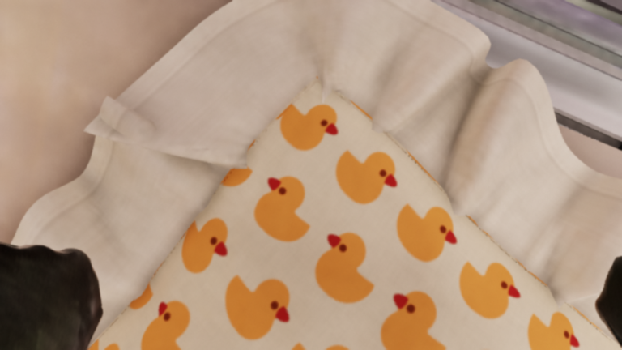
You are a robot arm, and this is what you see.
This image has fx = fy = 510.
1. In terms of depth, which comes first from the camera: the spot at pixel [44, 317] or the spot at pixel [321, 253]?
The spot at pixel [44, 317] is the nearer one.
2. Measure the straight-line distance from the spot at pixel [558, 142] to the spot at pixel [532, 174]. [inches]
The distance is about 0.4 inches.
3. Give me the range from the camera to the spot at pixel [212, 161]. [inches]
Around 5.2 inches.
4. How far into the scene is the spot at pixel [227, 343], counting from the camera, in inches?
Approximately 4.9 inches.
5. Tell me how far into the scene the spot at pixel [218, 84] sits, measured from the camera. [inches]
I'd estimate 5.5 inches.
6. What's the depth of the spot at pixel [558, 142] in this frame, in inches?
The spot at pixel [558, 142] sits about 5.5 inches away.
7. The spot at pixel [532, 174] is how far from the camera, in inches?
Depth: 5.6 inches.
